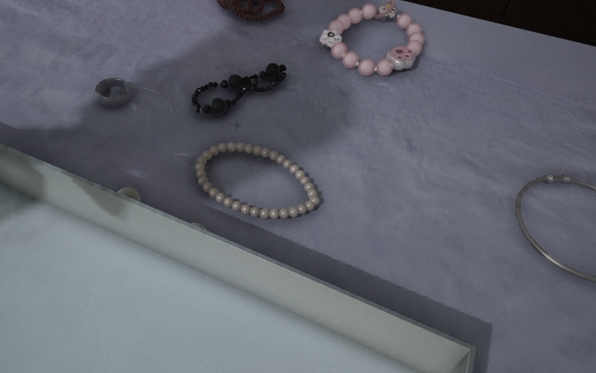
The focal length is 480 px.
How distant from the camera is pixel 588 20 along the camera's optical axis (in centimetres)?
121.0

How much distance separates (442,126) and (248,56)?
0.152 meters

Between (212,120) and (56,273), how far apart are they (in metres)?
0.135

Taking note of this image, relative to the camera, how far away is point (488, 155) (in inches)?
12.48

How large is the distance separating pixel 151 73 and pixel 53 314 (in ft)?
0.610

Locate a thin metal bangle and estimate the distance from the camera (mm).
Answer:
(564,180), 304 mm

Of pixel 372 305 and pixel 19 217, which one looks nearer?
pixel 372 305

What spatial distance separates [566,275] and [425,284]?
79 millimetres

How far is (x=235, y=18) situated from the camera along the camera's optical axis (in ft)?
1.300

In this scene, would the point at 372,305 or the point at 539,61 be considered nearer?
the point at 372,305

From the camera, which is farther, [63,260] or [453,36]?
[453,36]

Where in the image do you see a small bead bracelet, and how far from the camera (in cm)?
(250,148), 29.5 cm

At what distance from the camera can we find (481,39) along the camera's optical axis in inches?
15.97

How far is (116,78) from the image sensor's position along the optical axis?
32.3 centimetres

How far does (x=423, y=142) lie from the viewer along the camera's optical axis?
32.0 centimetres

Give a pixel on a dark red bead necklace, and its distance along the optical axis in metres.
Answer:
(238,7), 0.401 metres

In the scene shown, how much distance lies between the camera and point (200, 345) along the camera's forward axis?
218 mm

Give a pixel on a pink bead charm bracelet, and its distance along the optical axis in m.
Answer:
[395,61], 0.357 m

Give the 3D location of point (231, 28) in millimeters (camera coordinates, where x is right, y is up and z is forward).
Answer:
(-54, 128, 386)

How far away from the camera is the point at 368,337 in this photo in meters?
0.218

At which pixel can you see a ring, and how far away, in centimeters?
(120, 101), 31.5 centimeters

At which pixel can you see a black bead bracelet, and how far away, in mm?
(214, 106), 312 mm

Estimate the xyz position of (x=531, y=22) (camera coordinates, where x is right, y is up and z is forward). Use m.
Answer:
(0.603, 0.424, 1.255)
